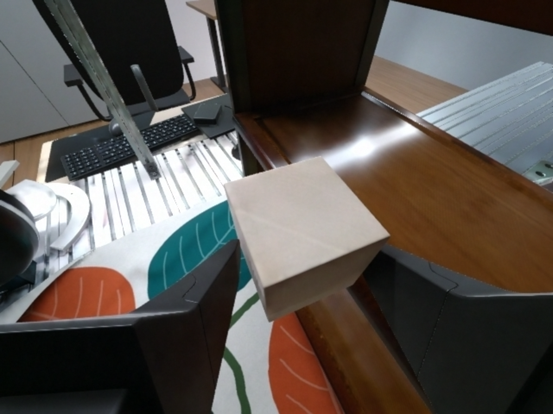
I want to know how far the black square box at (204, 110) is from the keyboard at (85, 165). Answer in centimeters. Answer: It comes to 37.8 cm.
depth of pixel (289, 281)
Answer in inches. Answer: I'd say 2.8 in.
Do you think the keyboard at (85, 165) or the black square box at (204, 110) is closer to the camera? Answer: It looks like the keyboard is nearer.
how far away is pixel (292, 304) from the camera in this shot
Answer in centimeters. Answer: Depth: 9.4 cm.
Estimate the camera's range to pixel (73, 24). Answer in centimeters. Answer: About 35.3 cm.
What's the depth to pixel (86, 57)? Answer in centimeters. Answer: Close to 39.1 cm.
